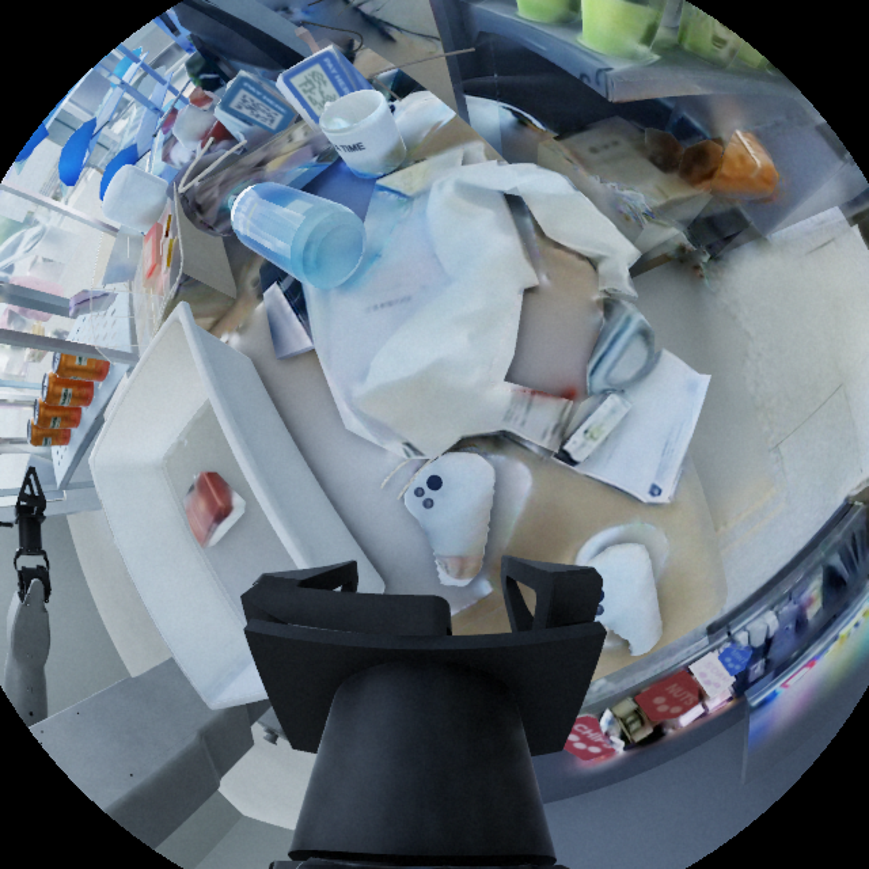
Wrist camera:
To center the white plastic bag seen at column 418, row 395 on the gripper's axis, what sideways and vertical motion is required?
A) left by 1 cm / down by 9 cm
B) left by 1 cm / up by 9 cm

B

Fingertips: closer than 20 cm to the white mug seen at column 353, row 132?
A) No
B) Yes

A

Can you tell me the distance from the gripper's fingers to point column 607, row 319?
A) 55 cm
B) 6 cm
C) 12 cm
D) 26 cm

D

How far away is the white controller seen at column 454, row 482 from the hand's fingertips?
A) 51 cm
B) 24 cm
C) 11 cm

C

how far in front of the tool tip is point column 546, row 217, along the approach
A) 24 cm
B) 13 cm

B

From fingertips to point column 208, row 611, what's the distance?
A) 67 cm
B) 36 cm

B

